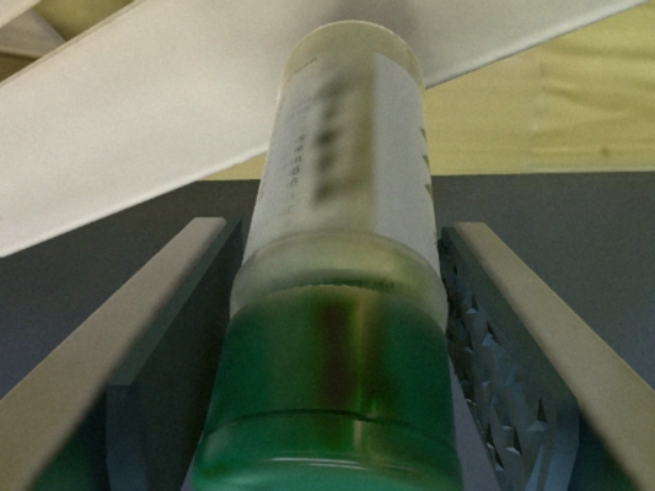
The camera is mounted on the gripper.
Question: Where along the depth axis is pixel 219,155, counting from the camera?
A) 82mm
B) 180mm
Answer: B

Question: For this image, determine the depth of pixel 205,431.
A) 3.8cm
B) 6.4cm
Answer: B

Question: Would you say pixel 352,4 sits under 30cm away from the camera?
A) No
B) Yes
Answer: B

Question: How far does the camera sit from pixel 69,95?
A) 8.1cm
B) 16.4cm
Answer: B

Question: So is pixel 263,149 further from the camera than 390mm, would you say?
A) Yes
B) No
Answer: B

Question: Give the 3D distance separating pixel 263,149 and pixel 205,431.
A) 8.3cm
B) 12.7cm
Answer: B

